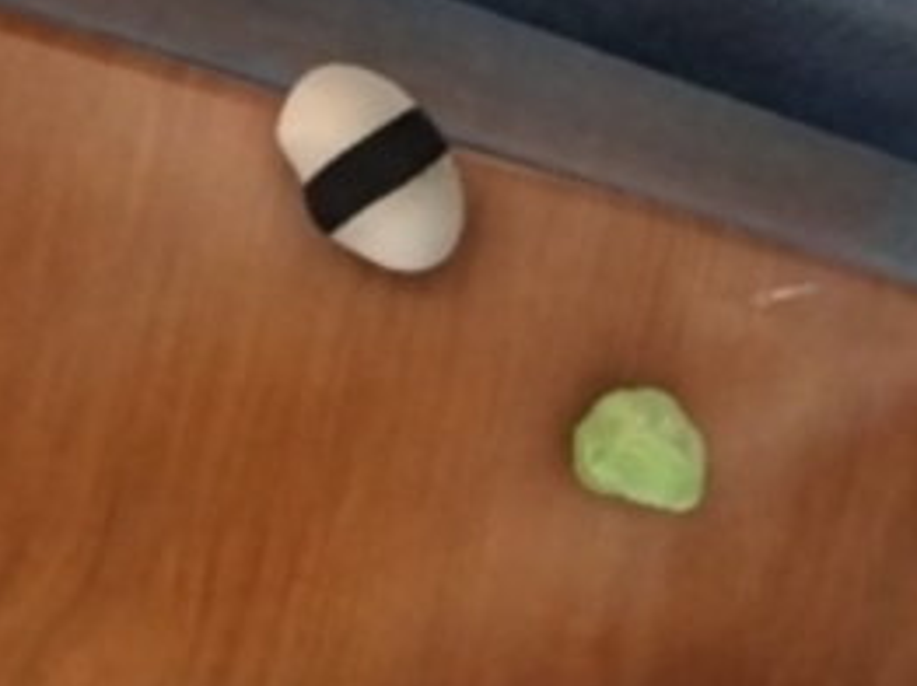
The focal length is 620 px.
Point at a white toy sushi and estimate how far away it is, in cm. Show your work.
Position in the image: (348, 190)
Opposite edges: (335, 67), (413, 269)
Apparent size = sqrt((413 - 335)^2 + (269 - 67)^2) = 217 px
Actual size: about 5.0 cm
Distance from the camera = focal length * actual size / apparent size = 620 * 5.0 / 217 = 14.3 cm
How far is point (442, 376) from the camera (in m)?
0.185
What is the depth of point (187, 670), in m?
0.173
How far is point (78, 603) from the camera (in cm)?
16.7
